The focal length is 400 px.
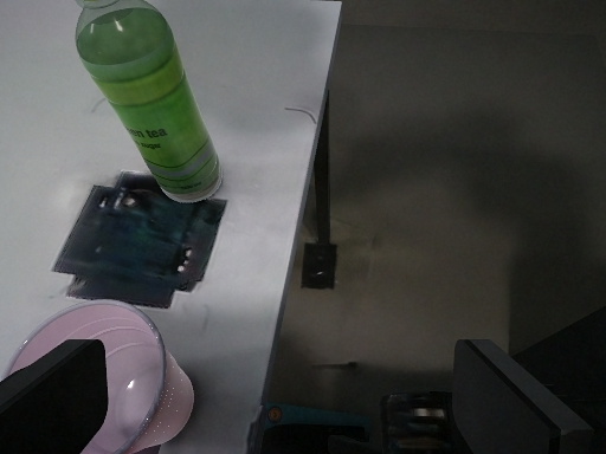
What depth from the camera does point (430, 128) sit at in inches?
56.49

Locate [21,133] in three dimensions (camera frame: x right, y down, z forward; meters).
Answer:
(-0.334, -0.112, 0.474)

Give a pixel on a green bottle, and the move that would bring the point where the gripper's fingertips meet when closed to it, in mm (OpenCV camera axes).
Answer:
(110, 30), offset (-116, -160, 148)

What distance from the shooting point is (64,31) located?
572 millimetres

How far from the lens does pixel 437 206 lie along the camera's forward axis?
4.168 ft

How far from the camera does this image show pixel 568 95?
1475 millimetres

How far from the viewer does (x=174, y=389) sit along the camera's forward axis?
9.85 inches

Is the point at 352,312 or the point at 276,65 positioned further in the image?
the point at 352,312

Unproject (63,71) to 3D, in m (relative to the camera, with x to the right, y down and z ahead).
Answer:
(-0.317, -0.206, 0.527)

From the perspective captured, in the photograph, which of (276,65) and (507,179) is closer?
(276,65)

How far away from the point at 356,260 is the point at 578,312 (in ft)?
2.00

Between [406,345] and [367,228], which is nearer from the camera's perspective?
[406,345]

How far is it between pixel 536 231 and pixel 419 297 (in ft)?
1.41

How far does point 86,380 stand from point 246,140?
0.38 metres

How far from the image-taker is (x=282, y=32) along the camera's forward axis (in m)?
0.54

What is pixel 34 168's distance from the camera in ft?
1.46

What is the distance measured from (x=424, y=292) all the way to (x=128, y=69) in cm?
102.4

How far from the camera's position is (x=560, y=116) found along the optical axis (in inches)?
56.15
